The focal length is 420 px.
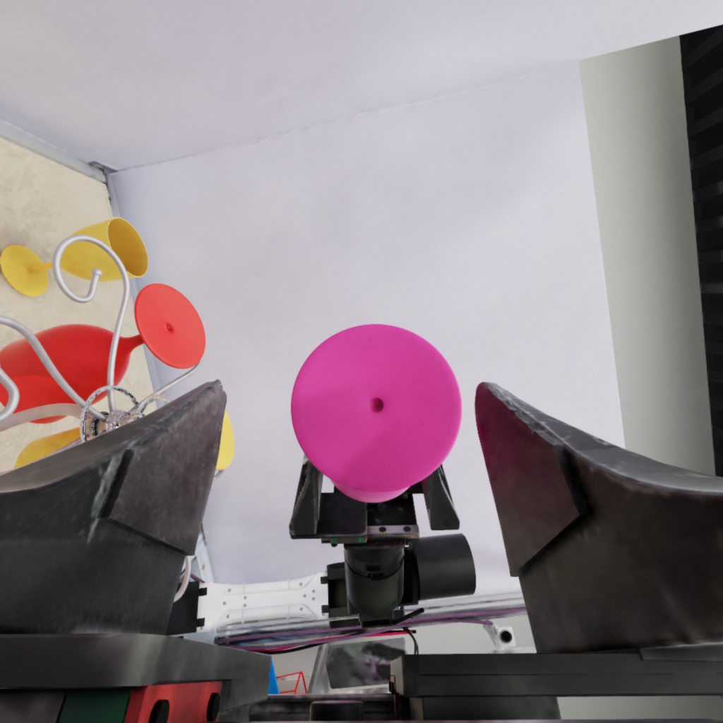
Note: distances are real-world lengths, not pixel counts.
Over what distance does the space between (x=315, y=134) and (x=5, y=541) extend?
914 mm

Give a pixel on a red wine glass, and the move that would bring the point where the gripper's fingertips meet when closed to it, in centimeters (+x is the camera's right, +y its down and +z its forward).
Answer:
(162, 332), offset (-16.0, -3.0, 20.1)

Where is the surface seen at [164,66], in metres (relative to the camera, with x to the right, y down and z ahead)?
(-0.277, -0.417, 0.594)

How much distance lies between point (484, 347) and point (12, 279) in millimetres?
785

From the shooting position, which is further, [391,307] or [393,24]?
[391,307]

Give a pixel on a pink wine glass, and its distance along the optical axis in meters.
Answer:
(383,377), 0.193 meters

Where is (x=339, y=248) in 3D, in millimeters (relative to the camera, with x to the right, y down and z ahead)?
(-44, -231, 859)

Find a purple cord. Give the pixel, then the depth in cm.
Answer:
[337,638], 88.7 cm

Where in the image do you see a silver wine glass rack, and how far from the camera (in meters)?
(97, 427), 0.282 meters

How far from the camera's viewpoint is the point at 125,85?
0.619 metres

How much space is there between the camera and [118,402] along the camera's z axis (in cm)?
76.2

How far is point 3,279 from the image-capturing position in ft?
1.908

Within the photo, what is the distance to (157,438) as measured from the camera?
10.2 centimetres

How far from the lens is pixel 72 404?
1.050 feet

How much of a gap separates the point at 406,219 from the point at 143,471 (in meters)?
0.816

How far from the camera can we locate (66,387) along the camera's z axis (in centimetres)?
25.2

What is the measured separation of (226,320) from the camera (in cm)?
90.3

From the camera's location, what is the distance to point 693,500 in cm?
5.7

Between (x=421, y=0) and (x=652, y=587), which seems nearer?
(x=652, y=587)

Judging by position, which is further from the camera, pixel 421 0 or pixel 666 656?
pixel 421 0

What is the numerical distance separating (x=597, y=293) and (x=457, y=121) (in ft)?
1.402
